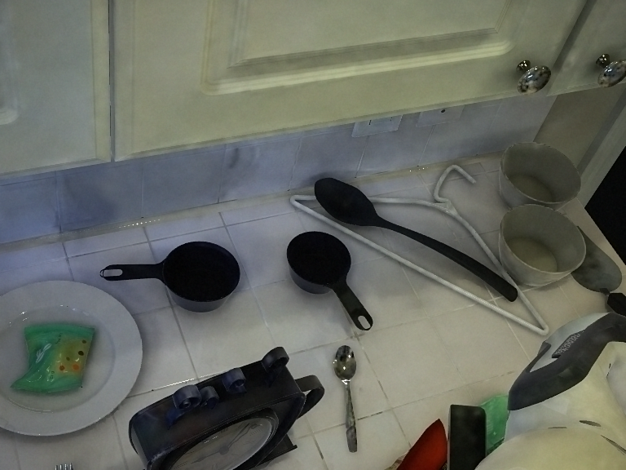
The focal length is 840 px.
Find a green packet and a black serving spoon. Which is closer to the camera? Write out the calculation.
Green packet: at (43, 374), depth ≈ 99.4 cm
Black serving spoon: at (358, 208), depth ≈ 125.9 cm
Comparison: 99.4 < 125.9
Answer: green packet
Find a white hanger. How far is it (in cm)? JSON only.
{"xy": [451, 210], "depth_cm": 129.1}
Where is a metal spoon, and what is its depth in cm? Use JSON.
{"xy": [346, 367], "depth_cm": 109.2}
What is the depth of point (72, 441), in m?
0.972
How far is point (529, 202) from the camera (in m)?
1.276
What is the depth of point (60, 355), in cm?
100.1
